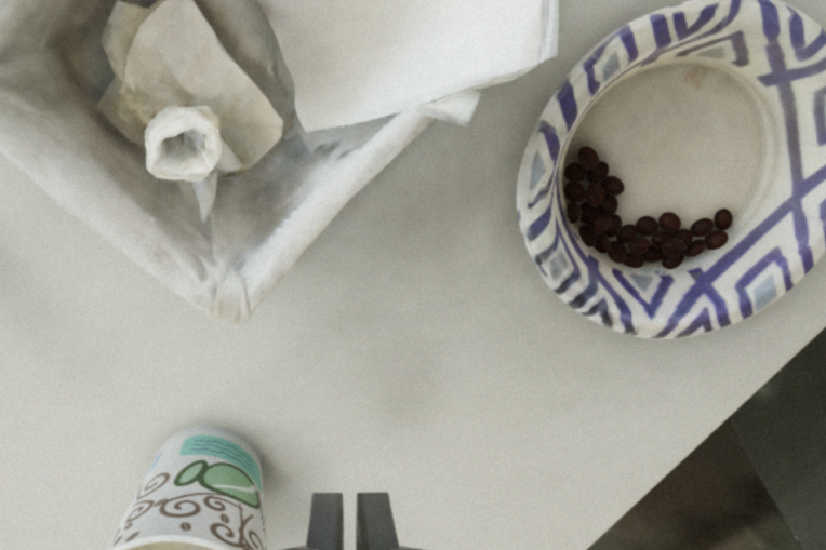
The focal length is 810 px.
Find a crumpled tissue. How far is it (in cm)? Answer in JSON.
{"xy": [177, 116], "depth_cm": 30.5}
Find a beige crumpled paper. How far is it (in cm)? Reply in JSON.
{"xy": [119, 45], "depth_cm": 33.0}
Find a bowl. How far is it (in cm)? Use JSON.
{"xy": [754, 85], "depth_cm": 36.8}
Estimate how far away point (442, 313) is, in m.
0.42
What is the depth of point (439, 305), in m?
0.42
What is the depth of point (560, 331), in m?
0.43
